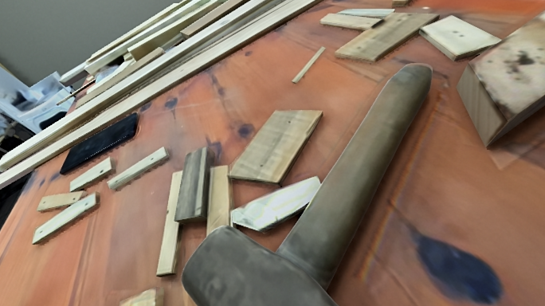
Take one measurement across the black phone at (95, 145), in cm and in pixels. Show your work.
True size ≈ 15.7 cm
Edge pixels: (62, 164), (138, 122)
Size in the image = √((138 − 62)² + (164 − 122)²) = 87 px
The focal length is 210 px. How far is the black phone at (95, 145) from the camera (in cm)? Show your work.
Depth = focal length × true size ÷ size in the image = 210 × 15.7 ÷ 87 = 37.9 cm
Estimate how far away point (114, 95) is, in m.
0.466
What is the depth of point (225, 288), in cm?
11.4
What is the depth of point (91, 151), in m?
0.365
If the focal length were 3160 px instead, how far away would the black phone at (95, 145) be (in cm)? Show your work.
Depth = focal length × true size ÷ size in the image = 3160 × 15.7 ÷ 87 = 570.3 cm
